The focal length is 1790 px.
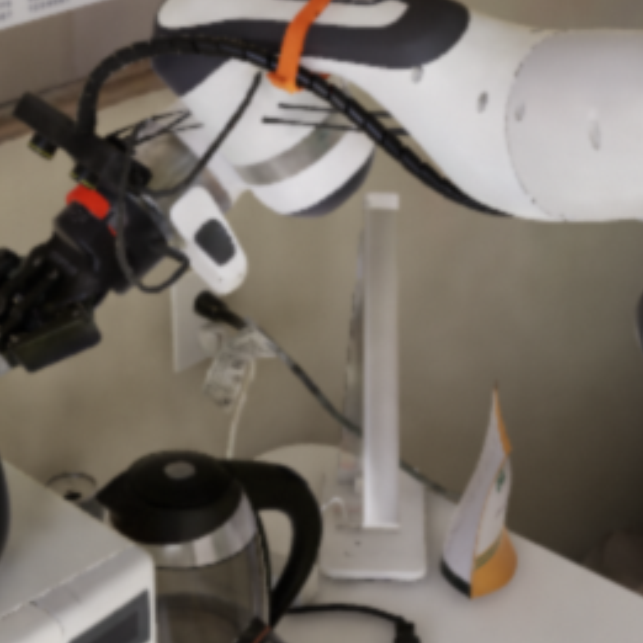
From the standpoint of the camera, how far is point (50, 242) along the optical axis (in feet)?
4.195

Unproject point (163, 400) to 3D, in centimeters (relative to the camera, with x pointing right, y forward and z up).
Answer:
(-16.7, 191.1, -8.3)

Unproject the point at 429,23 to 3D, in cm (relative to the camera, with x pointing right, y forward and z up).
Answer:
(6.3, 102.4, 17.2)

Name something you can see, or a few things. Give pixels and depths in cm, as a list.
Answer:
- white desk lamp [365, 405]: 170.1 cm

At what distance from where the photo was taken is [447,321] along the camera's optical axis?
2271 millimetres

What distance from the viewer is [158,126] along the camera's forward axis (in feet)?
4.120

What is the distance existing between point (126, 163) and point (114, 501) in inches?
19.69

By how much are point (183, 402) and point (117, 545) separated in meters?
0.589

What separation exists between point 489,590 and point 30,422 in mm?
486

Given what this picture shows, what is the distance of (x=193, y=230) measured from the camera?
4.086ft

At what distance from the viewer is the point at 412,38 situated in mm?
1023

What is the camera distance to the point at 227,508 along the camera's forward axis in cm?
158.4

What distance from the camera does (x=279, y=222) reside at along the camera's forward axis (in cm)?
195.8

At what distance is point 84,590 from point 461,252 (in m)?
1.040

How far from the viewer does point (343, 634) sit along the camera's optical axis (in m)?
1.769
